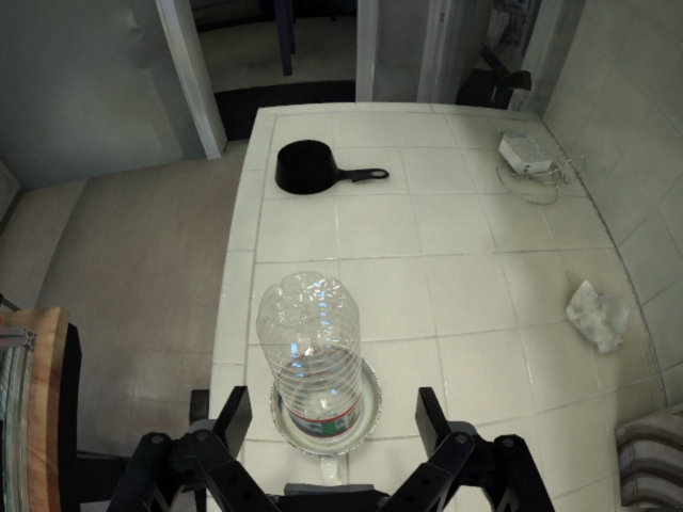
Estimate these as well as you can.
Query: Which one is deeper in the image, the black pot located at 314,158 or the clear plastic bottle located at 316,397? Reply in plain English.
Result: Of the two, the clear plastic bottle located at 316,397 and the black pot located at 314,158, the farther is the black pot.
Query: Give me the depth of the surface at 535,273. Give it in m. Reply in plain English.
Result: Measured from the camera, the surface at 535,273 is 0.410 m away.
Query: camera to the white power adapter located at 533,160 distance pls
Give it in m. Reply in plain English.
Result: Measured from the camera, the white power adapter located at 533,160 is 0.481 m away.
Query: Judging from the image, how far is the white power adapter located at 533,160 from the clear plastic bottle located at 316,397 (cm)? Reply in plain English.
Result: The actual distance between the white power adapter located at 533,160 and the clear plastic bottle located at 316,397 is close to 50.6 cm.
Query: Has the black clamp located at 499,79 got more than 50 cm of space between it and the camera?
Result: Yep.
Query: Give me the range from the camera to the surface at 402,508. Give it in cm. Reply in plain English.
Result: The range from the camera to the surface at 402,508 is 7.7 cm.
